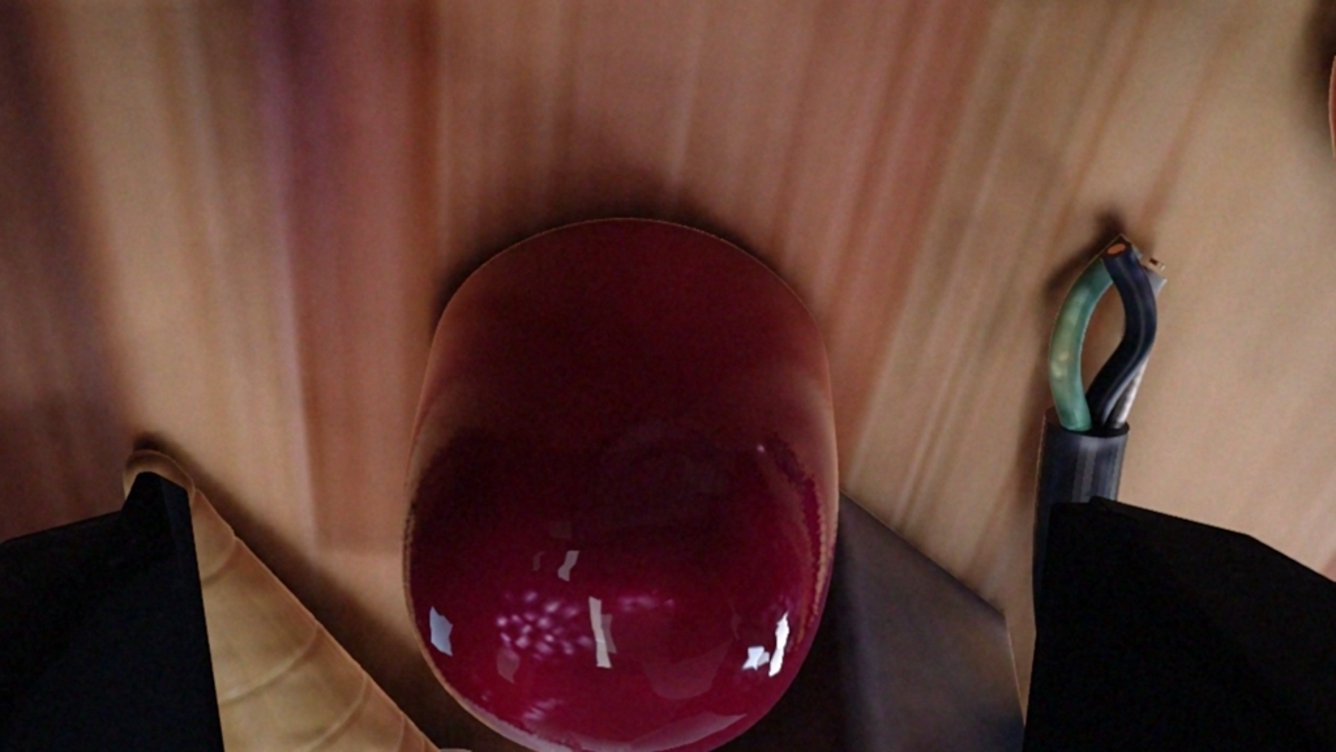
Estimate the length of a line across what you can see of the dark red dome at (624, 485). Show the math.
Physical size ≈ 3.5 cm
Endpoints: (403, 485), (837, 485)
Size in pixels = 837 − 403 = 434 px
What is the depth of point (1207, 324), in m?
0.11
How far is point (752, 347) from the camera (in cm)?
9.3
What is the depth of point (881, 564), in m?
0.12
